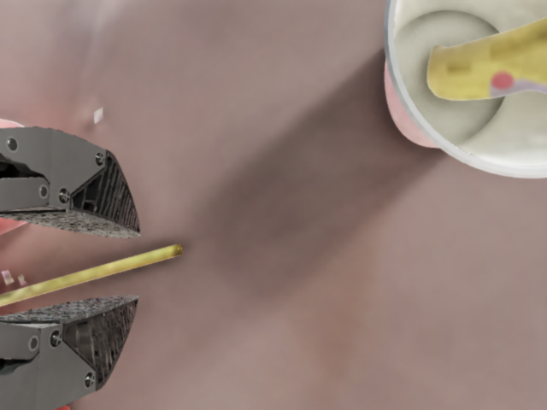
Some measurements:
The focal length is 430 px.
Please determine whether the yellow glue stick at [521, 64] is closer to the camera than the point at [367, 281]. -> Yes
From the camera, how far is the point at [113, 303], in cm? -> 16.2cm
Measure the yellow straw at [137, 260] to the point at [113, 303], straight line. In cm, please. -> 5.7cm
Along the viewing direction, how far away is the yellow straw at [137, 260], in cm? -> 21.8cm
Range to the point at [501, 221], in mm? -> 192mm
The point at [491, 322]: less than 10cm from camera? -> No
